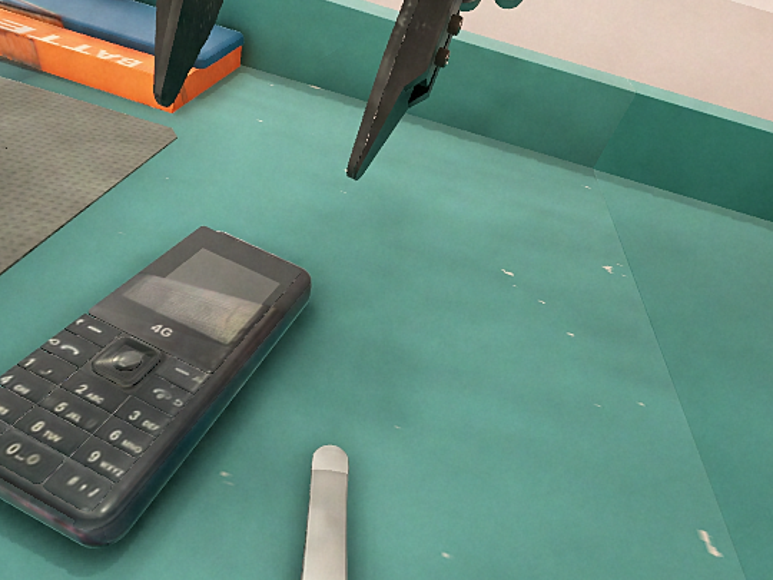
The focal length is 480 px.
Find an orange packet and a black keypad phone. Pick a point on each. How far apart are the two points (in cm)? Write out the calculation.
Orange packet: pixel (119, 72), depth ≈ 31.5 cm
Black keypad phone: pixel (148, 338), depth ≈ 16.3 cm
Difference across the image ≈ 18.9 cm
Depth difference = 31.5 - 16.3 = 15.2 cm
Distance = √(difference across the image² + depth difference²) = √(18.9² + 15.2²) = 24.3 cm
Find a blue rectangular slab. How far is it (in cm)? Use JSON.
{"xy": [59, 3], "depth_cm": 34.8}
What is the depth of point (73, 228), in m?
0.219
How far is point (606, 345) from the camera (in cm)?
23.9
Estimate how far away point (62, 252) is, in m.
0.206
